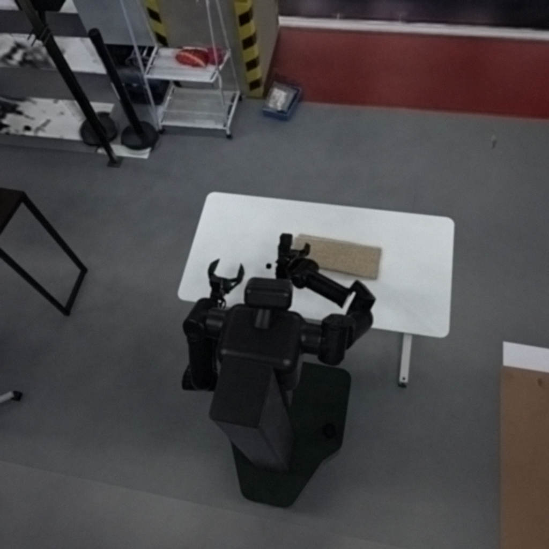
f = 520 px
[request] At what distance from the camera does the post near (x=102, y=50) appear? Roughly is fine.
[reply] 11 feet or so.
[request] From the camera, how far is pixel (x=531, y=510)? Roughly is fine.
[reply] Looks like 8 feet.
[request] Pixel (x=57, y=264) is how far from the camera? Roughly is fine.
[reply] The depth is 11 feet.
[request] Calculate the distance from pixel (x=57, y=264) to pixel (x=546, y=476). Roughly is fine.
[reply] roughly 10 feet
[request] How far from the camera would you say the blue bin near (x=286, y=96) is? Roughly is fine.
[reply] 12 feet or so.
